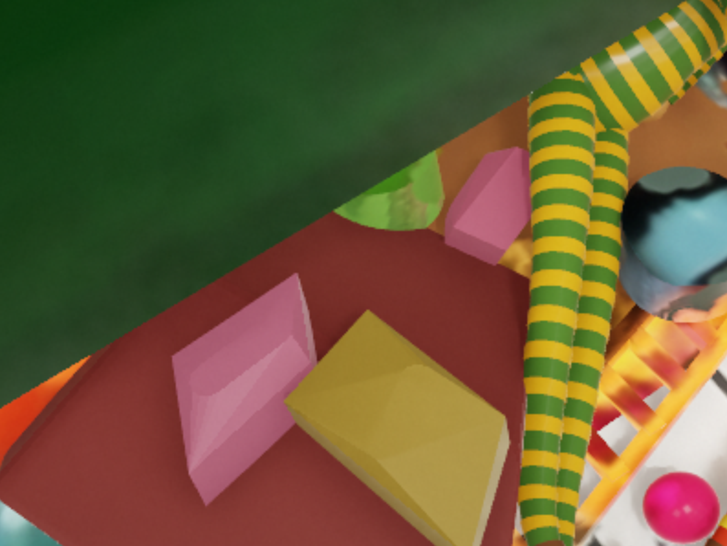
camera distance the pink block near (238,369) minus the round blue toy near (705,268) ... -5.5 cm
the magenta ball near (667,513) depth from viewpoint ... 33.7 cm
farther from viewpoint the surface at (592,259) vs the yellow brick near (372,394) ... the surface at (592,259)
